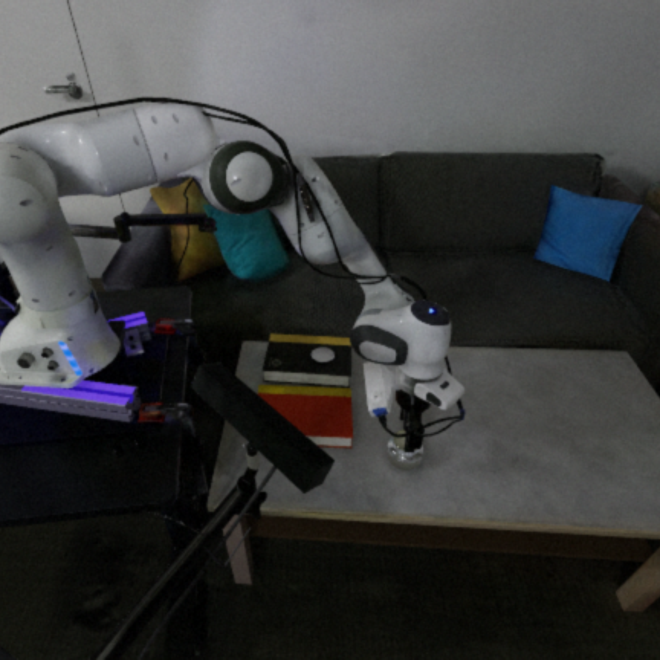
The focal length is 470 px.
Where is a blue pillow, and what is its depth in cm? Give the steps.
Location: (601, 228)
Edge pixels: (577, 271), (595, 197)
Apparent span = √((595 - 577)² + (271 - 197)²) = 76 px
Actual span ≈ 25.8 cm
Depth = focal length · actual span / apparent span = 470 · 25.8 / 76 = 159.6 cm
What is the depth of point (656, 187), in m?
1.722
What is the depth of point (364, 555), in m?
1.376
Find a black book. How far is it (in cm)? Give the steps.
Location: (291, 368)
Edge pixels: (266, 357), (351, 363)
Apparent span = √((351 - 266)² + (363 - 357)²) = 85 px
Actual span ≈ 23.7 cm
Depth = focal length · actual span / apparent span = 470 · 23.7 / 85 = 131.0 cm
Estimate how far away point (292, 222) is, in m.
0.779
